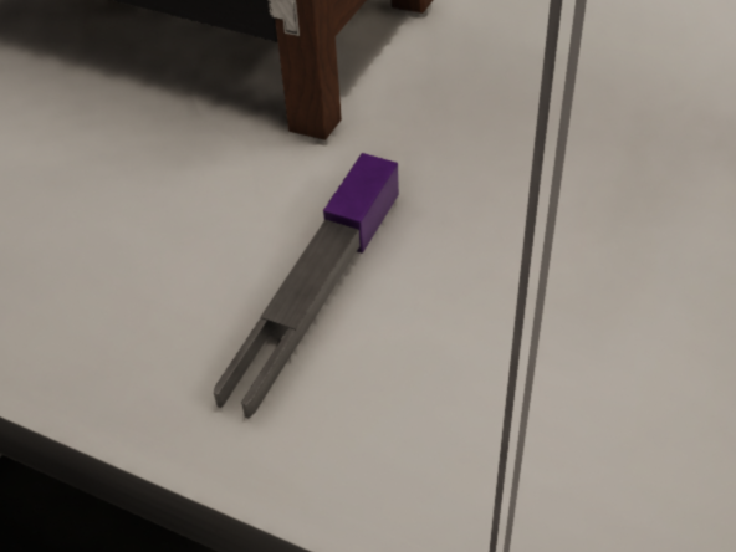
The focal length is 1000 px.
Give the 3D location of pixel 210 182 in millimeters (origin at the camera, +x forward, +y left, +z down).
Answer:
(364, 57, -34)

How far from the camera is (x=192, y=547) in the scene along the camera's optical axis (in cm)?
109.0

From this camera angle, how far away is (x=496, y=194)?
1.171ft

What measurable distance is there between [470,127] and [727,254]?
0.106m

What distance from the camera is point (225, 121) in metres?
0.389

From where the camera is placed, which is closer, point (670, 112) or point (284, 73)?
point (284, 73)

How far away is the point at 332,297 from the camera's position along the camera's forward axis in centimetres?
32.3

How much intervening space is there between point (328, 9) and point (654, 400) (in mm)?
171

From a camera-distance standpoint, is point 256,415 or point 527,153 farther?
point 527,153

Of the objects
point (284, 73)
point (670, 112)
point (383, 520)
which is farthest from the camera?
point (670, 112)

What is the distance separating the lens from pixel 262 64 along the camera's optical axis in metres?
0.416

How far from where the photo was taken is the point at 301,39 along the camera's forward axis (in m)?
0.351

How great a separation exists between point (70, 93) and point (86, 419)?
166mm

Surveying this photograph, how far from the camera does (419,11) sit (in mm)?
435

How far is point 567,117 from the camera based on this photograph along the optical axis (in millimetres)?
134

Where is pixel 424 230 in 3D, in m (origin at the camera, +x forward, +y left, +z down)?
(0.345, -0.019, -0.016)

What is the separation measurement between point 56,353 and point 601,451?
0.545 feet
